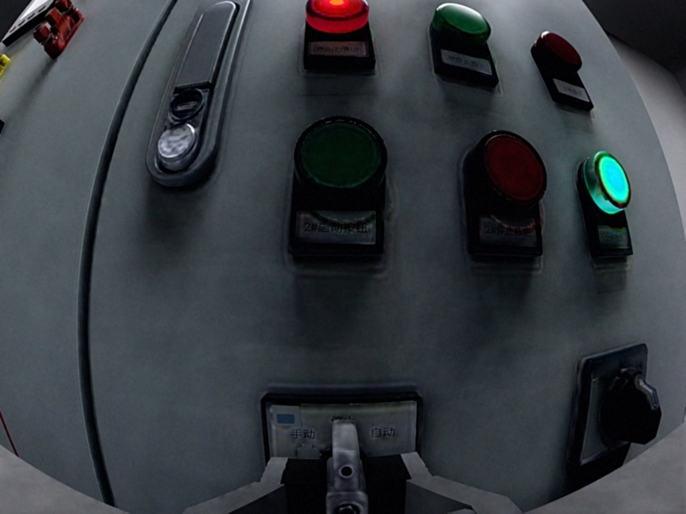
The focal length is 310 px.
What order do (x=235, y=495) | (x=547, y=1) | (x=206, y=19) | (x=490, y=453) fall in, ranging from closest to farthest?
(x=235, y=495) → (x=490, y=453) → (x=206, y=19) → (x=547, y=1)

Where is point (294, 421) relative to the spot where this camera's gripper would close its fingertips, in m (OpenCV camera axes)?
(-0.015, -0.015, 0.008)

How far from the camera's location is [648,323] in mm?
97

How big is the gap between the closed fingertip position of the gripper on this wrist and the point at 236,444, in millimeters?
38

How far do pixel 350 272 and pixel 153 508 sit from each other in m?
0.127

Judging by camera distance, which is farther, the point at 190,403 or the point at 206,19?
the point at 206,19

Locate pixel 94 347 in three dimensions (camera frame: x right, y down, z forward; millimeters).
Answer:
(-97, 35, 89)

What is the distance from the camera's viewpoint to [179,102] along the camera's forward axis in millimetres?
99

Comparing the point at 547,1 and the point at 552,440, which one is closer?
the point at 552,440

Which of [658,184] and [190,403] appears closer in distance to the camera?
[190,403]

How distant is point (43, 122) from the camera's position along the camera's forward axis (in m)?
0.106

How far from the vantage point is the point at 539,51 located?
11.3 centimetres

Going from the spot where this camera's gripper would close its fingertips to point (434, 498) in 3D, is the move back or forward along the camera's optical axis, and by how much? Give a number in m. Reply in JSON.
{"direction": "back", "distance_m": 0.025}

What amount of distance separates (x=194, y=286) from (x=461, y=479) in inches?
4.59

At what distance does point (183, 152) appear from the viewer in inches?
3.69

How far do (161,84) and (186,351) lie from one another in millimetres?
117

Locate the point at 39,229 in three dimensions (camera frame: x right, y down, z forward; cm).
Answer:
(-14.6, -1.3, 9.6)

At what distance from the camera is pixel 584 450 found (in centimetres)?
8.0

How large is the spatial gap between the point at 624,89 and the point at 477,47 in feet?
0.432

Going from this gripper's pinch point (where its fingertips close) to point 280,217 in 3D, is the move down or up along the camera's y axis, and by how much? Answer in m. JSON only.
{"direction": "up", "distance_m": 0.077}

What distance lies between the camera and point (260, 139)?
0.104 metres

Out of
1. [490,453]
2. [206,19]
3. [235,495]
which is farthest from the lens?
[206,19]

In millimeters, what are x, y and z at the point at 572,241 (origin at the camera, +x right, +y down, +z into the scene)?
(94, -6, 102)

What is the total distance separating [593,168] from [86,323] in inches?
8.69

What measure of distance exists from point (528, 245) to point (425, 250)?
0.039 meters

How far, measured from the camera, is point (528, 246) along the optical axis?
95mm

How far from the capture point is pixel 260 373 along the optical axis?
0.297ft
